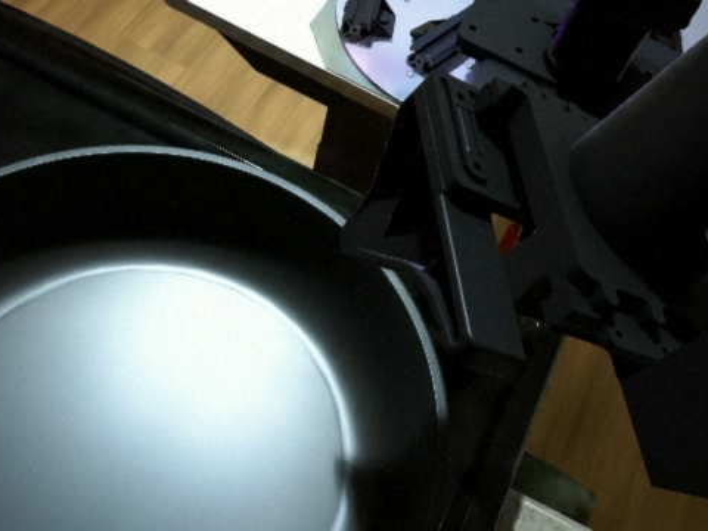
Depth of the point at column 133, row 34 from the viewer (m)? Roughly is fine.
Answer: 1.75
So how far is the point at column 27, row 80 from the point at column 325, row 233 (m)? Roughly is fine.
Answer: 0.23
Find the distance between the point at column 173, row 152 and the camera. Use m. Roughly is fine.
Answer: 0.43
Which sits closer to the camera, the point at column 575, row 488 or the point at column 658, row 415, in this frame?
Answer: point at column 658, row 415
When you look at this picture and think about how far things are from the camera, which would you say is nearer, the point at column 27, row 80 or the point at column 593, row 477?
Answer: point at column 27, row 80
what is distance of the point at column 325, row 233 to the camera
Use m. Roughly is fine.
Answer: 0.43
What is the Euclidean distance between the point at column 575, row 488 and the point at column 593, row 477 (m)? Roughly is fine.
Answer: 0.09
